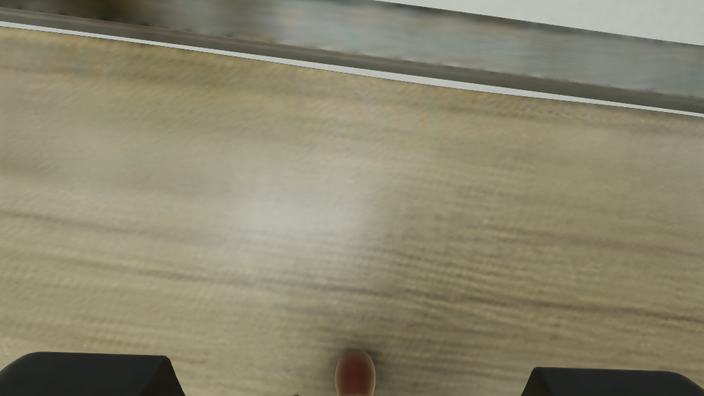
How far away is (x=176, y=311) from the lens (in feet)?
0.677

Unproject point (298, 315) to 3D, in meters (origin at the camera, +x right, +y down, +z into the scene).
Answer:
(-0.027, 0.060, 0.206)

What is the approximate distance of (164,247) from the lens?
0.685 feet

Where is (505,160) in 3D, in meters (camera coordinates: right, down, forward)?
(0.081, -0.020, 0.211)

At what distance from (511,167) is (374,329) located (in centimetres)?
11.0

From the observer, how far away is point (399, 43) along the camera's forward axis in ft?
0.711

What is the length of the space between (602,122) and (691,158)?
49 mm

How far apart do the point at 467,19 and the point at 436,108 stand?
5.2 cm

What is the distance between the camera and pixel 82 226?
0.689 ft

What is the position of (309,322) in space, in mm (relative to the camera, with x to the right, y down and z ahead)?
(-22, 64, 205)

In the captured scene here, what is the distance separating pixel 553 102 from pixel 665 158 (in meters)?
0.065

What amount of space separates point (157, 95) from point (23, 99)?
7.2 centimetres

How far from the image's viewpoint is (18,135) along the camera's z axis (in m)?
0.214

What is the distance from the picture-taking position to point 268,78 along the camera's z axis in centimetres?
21.6

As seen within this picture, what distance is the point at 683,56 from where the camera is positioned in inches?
8.47

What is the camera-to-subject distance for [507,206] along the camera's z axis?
20.9cm

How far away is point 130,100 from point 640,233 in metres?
0.277

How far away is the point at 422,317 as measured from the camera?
205mm
